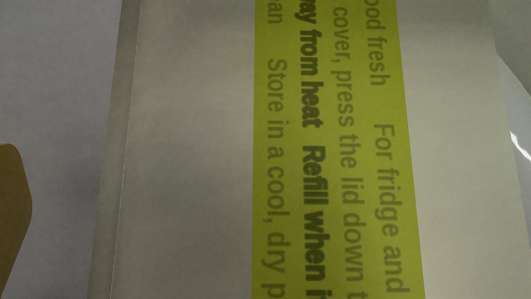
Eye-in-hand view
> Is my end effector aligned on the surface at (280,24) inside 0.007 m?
No.
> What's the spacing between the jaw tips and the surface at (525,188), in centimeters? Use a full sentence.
Measured from the fingertips, the surface at (525,188) is 12.6 cm away.
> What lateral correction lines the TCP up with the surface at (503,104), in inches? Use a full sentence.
Relative to the jaws, the side-to-side position of the surface at (503,104) is 1.5 in to the right.
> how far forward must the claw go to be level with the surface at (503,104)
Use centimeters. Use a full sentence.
The surface at (503,104) lies ahead of the gripper tips, along the gripper axis, by 1.5 cm.
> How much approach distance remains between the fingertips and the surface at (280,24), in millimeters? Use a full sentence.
Moving straight along its axis, the tool tip reaches the level of the surface at (280,24) after 27 mm.
